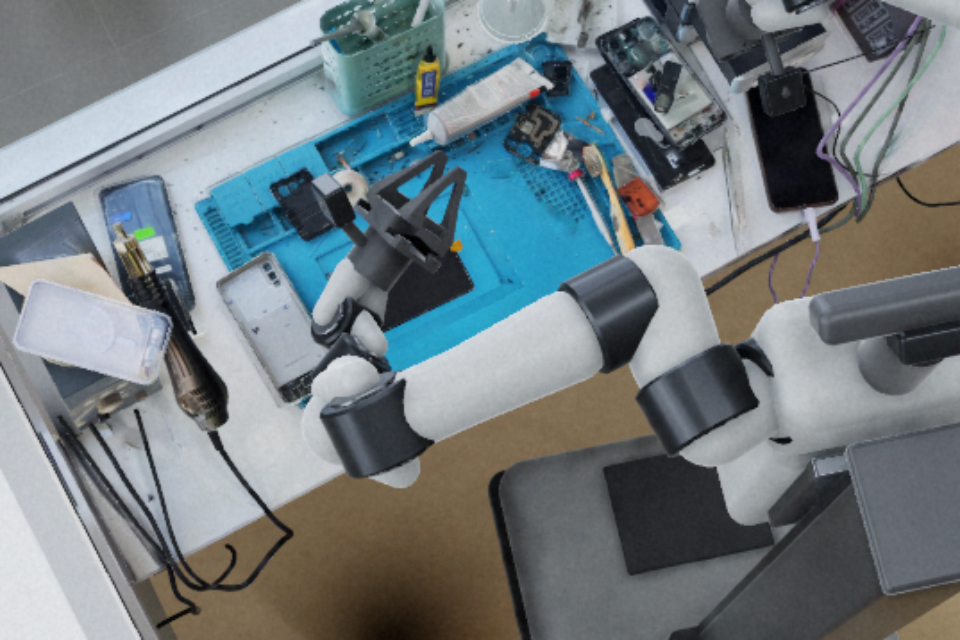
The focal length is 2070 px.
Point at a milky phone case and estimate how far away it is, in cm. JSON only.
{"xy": [117, 331], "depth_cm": 209.9}
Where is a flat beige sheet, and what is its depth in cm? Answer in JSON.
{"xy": [63, 269], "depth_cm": 211.7}
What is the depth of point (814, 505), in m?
1.948
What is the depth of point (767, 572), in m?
2.126
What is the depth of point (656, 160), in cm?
235.7
